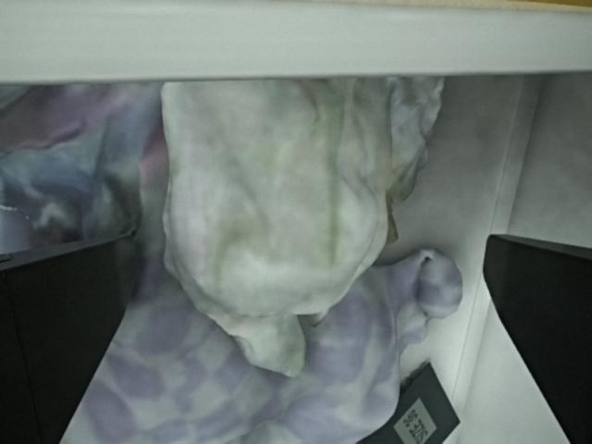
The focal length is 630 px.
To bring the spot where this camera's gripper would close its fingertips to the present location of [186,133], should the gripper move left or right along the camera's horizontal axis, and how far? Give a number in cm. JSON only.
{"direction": "left", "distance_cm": 2.8}

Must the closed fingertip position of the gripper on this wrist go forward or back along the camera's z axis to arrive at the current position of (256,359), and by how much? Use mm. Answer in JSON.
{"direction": "forward", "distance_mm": 53}

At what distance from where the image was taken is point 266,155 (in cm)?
13.8

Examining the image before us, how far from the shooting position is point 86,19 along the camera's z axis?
3.7cm

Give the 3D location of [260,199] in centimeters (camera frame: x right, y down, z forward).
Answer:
(-0.8, -0.5, 14.2)

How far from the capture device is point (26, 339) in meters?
0.097

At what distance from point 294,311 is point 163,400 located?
0.064 m

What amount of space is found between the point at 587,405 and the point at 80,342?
8.8 centimetres

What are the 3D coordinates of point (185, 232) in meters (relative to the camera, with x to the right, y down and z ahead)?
(-0.024, 0.002, 0.139)

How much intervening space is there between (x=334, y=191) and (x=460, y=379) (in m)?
0.227

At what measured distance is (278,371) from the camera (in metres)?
0.225

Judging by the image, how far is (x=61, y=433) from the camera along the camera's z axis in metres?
0.110

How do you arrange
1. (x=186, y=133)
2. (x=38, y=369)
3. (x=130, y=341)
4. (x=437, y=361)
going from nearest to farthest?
(x=38, y=369) < (x=186, y=133) < (x=130, y=341) < (x=437, y=361)

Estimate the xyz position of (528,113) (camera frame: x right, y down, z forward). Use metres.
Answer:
(0.103, -0.048, 0.281)

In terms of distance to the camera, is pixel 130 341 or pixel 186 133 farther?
pixel 130 341

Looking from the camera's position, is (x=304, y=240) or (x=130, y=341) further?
(x=130, y=341)

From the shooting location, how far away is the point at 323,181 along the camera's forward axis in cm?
14.6

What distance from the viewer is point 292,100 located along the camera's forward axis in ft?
0.444

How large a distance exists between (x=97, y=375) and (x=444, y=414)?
7.89 inches

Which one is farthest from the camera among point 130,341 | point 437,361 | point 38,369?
point 437,361

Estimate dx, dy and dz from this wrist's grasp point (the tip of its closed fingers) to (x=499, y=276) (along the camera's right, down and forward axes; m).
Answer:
(0.040, 0.005, -0.011)

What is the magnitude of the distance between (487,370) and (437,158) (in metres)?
0.131

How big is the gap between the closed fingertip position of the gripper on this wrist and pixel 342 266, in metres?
0.012

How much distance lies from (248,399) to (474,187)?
138mm

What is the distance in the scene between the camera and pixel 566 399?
4.33 inches

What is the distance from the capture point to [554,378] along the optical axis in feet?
0.372

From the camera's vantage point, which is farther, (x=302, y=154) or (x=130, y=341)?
(x=130, y=341)
